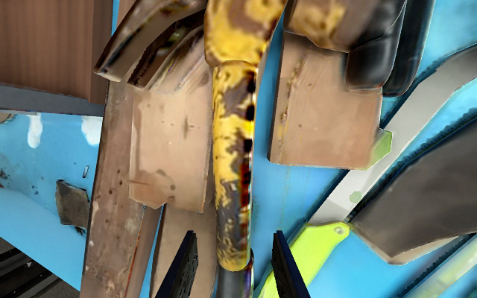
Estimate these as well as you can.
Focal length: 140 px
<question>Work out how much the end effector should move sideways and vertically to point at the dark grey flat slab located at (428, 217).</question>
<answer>right: 13.4 centimetres; up: 1.8 centimetres</answer>
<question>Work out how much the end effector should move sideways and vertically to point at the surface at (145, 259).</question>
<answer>left: 10.3 centimetres; down: 7.2 centimetres</answer>
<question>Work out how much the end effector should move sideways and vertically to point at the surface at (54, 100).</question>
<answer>left: 15.1 centimetres; up: 9.9 centimetres</answer>
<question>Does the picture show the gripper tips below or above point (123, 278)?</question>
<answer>above</answer>
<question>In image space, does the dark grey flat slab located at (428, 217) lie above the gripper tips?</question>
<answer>yes</answer>
